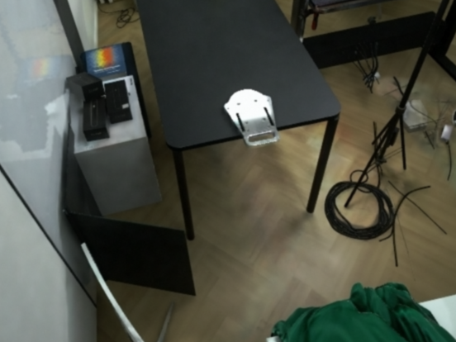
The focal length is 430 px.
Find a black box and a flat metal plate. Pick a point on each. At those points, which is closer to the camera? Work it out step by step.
Black box: pixel (93, 118), depth ≈ 187.6 cm
Flat metal plate: pixel (242, 103), depth ≈ 166.8 cm
Comparison: 166.8 < 187.6
Closer to the camera: flat metal plate
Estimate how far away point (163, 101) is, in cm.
173.6
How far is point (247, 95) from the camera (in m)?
1.697
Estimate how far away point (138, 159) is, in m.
1.985
